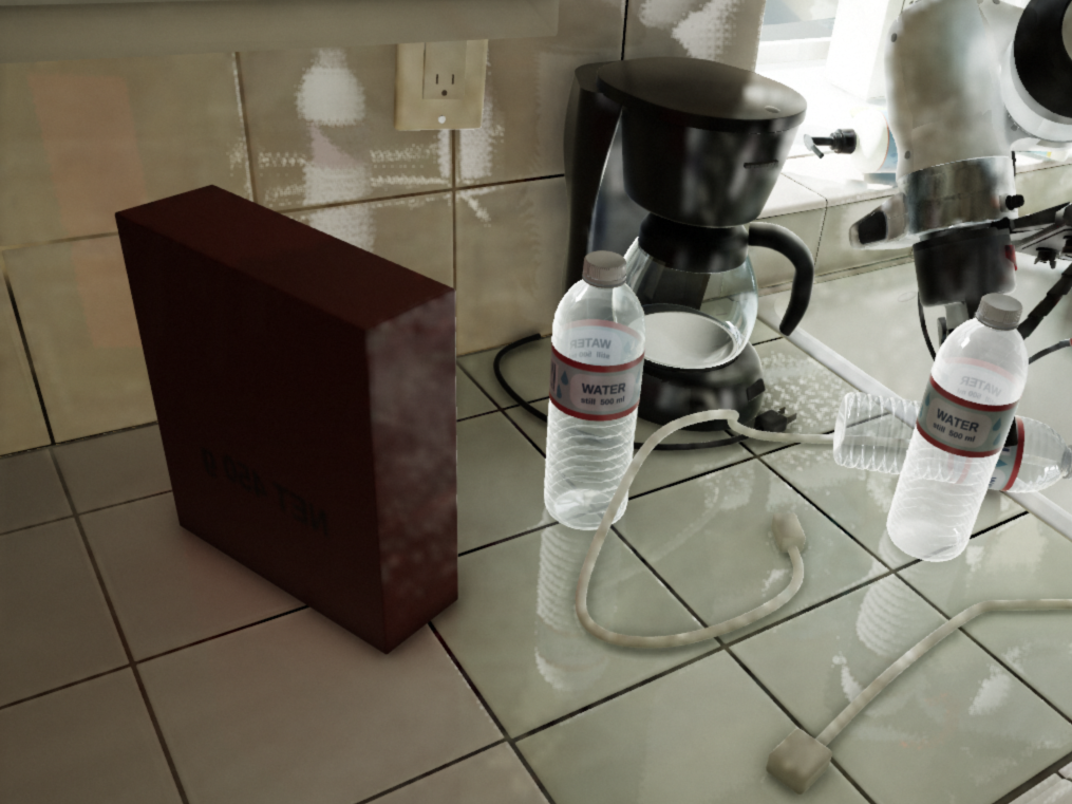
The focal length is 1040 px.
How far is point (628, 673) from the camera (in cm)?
64.0
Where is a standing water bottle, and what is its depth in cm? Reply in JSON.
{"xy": [947, 481], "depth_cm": 71.5}
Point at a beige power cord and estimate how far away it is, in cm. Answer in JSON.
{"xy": [792, 767], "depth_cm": 57.6}
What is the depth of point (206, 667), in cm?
60.6
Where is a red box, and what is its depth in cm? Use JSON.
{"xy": [267, 321], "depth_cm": 53.8}
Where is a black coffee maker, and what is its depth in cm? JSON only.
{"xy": [710, 152], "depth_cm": 74.0}
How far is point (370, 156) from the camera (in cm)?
77.4
